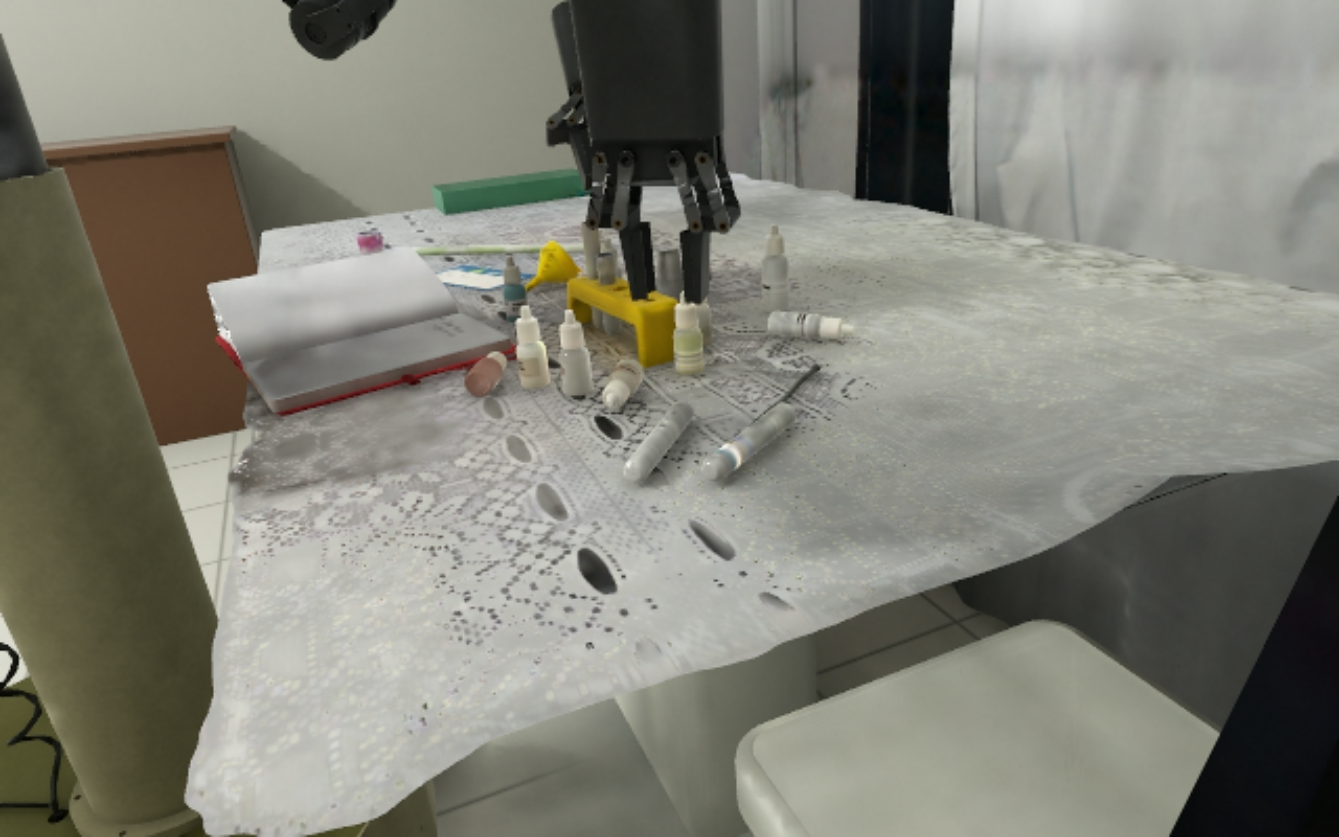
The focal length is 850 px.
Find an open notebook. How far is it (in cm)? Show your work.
Location: (394, 337)
Edge pixels: (228, 353), (458, 307)
Size in the image = sqrt((458 - 228)^2 + (353 - 307)^2) = 235 px
Real size: about 22.7 cm
Distance = focal length * real size / size in the image = 850 * 22.7 / 235 = 82.1 cm
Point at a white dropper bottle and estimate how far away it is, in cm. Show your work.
Location: (787, 319)
Edge pixels: (768, 322), (819, 327)
Size in the image = sqrt((819 - 768)^2 + (327 - 322)^2) = 51 px
Real size: about 4.7 cm
Distance = focal length * real size / size in the image = 850 * 4.7 / 51 = 78.3 cm
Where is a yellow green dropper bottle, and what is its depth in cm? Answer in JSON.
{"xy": [689, 342], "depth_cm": 68.8}
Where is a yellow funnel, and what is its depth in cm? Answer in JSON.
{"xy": [553, 266], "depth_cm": 98.1}
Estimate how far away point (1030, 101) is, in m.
1.220
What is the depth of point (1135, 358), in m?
0.664
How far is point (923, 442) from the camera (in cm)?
55.5
